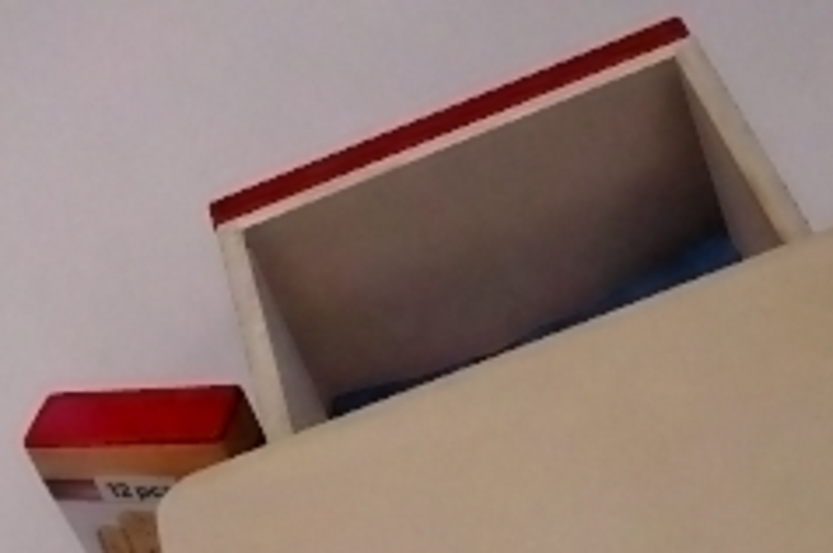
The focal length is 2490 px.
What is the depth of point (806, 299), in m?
0.44
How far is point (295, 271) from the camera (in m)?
0.56
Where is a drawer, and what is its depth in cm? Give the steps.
Position in the image: (474, 187)
Edges: (238, 320), (748, 123)
Apparent span = sqrt((748 - 238)**2 + (320 - 123)**2) = 547 px
Actual span ~ 11.3 cm
Depth = focal length * actual span / apparent span = 2490 * 11.3 / 547 = 51.4 cm
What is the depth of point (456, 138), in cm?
54.7
